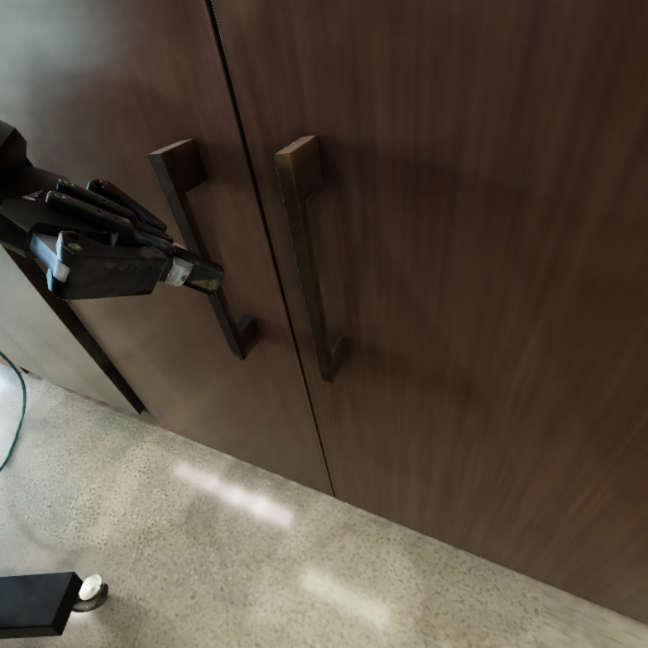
Does the spot at pixel (x=291, y=447) appear closer to the camera than the spot at pixel (x=386, y=445) in this picture? (yes/no)
=> no
Does the spot at pixel (x=472, y=597) appear closer to the camera than the spot at pixel (x=207, y=180) in this picture? (yes/no)
=> no
I want to know how far the spot at pixel (x=207, y=180) is from the spot at pixel (x=472, y=597). In centimetres, please.
=> 72.3 cm
